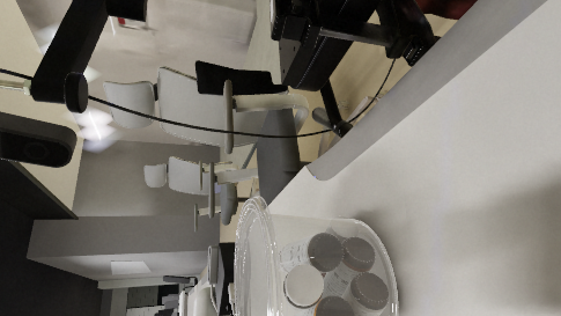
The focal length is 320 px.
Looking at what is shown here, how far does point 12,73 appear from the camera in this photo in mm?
317

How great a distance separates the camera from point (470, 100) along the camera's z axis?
14.5 centimetres

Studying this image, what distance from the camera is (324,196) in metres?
0.290

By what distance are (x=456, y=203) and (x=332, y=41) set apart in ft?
0.544

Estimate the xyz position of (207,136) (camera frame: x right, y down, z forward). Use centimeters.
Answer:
(-39.2, -11.8, 176.4)

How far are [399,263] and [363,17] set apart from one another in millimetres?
176

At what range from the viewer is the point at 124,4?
359mm

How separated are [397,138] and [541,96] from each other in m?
0.084

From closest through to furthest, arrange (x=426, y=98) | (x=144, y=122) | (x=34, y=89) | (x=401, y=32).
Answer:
1. (x=426, y=98)
2. (x=401, y=32)
3. (x=34, y=89)
4. (x=144, y=122)

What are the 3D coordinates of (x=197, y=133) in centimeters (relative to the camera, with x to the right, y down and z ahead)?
(-44.6, -13.0, 175.8)

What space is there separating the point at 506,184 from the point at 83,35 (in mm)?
353

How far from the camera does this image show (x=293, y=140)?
1376 millimetres

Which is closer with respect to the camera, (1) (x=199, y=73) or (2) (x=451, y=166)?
(2) (x=451, y=166)

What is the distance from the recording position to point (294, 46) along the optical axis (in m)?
0.281

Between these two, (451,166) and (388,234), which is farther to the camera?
(388,234)

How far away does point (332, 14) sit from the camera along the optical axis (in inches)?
9.52

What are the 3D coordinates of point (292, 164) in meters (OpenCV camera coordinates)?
(0.052, 0.030, 1.325)

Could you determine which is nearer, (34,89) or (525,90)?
(525,90)

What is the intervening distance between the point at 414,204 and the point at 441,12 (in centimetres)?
21.4

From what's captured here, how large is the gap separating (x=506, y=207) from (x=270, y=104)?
1219mm

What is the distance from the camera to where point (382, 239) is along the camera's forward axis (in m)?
0.202

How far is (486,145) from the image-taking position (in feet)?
0.443

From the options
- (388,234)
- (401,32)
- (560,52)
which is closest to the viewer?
(560,52)
